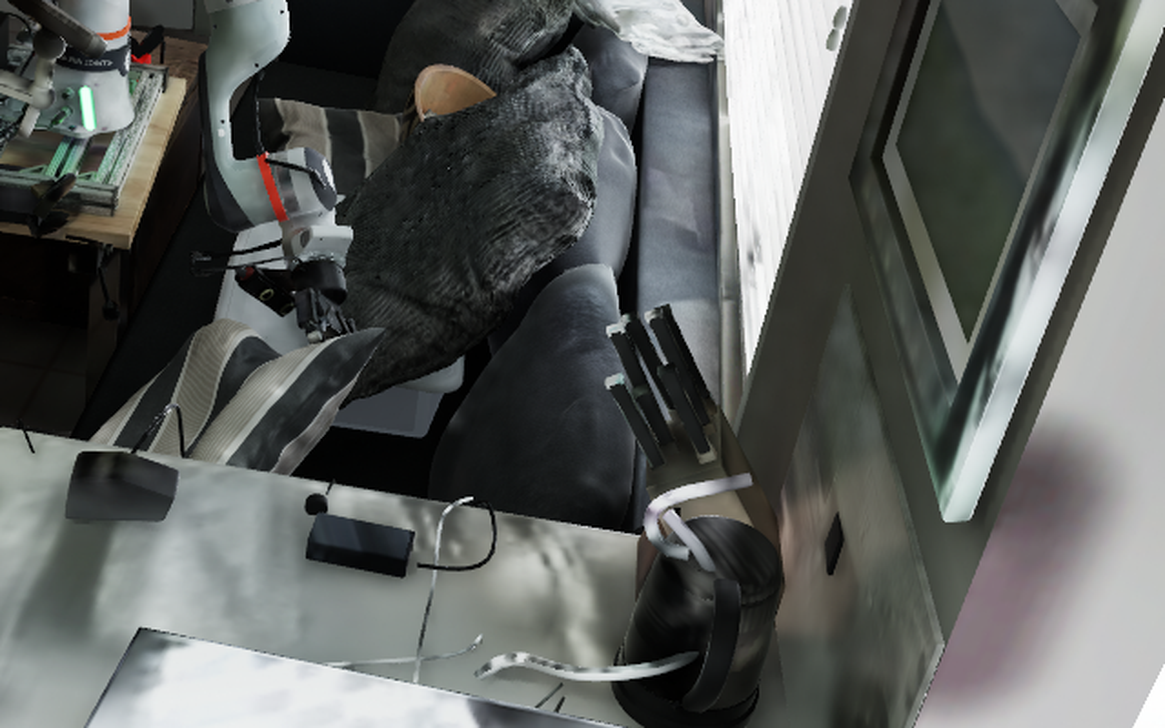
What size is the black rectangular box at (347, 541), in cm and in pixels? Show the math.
True size ≈ 11.0 cm
Opposite edges: (309, 534), (411, 555)
Size in the image = √((411 − 309)² + (555 − 534)²) = 104 px
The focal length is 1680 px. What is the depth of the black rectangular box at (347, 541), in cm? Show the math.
Distance = focal length × true size ÷ size in the image = 1680 × 11.0 ÷ 104 = 177.7 cm
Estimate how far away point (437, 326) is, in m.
2.622
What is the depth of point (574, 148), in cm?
263.5
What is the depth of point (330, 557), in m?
1.783
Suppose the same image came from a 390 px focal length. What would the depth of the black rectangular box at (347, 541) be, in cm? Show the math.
Distance = focal length × true size ÷ size in the image = 390 × 11.0 ÷ 104 = 41.2 cm
